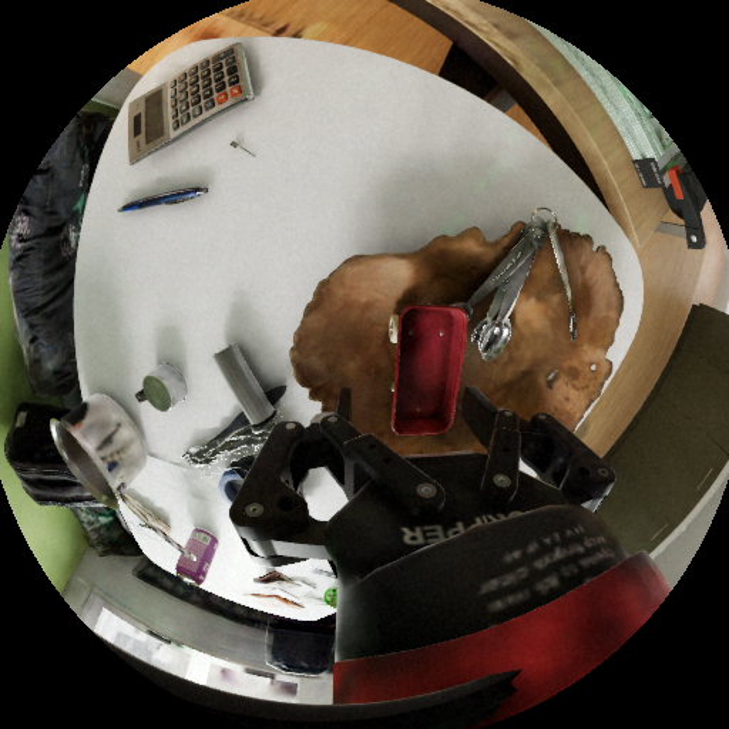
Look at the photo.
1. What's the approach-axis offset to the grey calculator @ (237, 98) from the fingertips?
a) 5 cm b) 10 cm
a)
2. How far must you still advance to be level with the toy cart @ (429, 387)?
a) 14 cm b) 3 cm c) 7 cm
b)
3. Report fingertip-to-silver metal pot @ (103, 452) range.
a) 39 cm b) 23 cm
a)
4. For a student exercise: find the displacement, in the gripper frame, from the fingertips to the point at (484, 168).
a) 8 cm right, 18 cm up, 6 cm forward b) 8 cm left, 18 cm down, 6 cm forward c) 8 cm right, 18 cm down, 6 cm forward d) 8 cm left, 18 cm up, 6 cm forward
a)
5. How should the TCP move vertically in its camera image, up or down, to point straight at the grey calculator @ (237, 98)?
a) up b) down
a)
